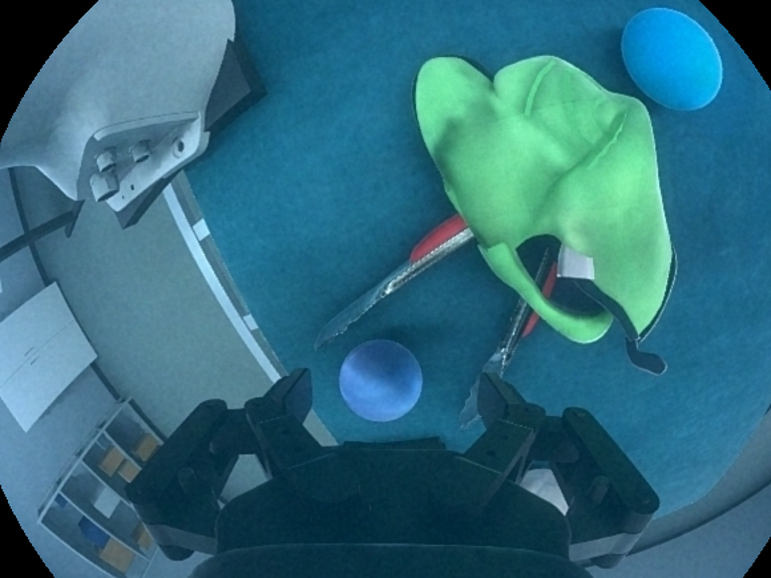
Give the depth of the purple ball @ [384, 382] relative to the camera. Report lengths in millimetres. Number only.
188

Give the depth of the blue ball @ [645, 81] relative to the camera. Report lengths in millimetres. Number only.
83

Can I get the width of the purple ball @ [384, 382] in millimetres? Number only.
57

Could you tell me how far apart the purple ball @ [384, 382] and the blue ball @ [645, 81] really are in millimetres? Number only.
239

